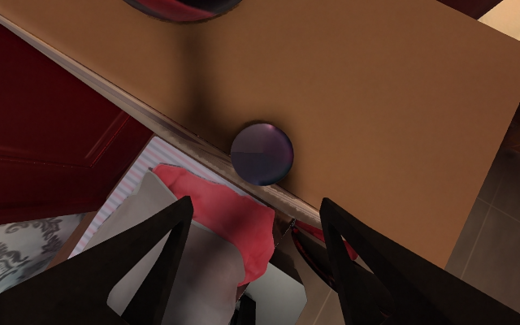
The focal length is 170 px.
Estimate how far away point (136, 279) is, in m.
0.565
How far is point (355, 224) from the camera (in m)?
0.076
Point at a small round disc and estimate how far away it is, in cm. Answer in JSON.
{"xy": [266, 149], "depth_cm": 14.6}
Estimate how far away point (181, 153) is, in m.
0.649
